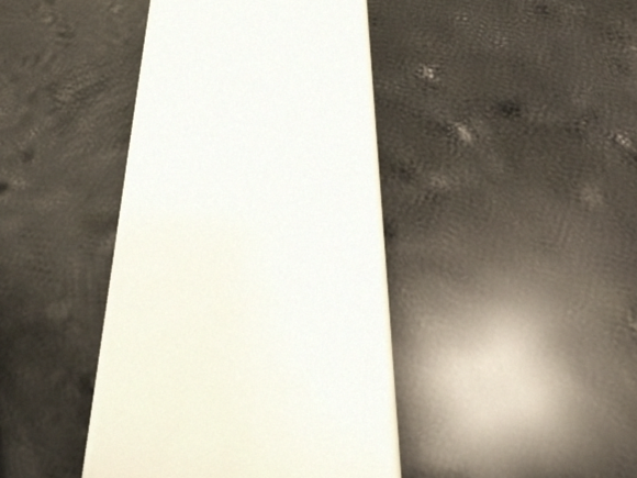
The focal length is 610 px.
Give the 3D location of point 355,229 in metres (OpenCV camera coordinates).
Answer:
(0.005, -0.001, 0.085)

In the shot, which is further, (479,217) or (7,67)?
(7,67)

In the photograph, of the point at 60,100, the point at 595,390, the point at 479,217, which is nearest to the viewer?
the point at 595,390

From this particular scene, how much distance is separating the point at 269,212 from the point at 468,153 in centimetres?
5.7

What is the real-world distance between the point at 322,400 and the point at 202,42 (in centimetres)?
6.5

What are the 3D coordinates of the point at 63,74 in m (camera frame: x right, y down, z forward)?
(-0.062, -0.039, 0.151)

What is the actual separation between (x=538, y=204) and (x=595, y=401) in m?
0.039

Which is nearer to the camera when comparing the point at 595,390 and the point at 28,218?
the point at 595,390

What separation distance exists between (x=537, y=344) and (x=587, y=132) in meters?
0.050

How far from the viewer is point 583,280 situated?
0.110 metres

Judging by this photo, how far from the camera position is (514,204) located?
120 millimetres

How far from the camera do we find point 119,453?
0.233ft

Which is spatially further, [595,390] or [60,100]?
[60,100]

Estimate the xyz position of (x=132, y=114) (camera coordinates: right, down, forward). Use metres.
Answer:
(-0.043, -0.028, 0.141)

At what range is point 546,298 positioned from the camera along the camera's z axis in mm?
108

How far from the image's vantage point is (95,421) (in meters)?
0.073

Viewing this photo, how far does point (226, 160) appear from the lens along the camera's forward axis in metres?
0.092

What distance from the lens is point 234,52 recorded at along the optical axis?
0.341 feet

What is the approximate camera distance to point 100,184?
0.131 meters

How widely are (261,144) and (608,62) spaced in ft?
0.290

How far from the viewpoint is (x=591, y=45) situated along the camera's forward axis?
5.60 inches

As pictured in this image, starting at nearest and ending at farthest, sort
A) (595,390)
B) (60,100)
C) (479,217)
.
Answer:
(595,390) → (479,217) → (60,100)

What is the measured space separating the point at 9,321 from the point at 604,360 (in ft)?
0.352
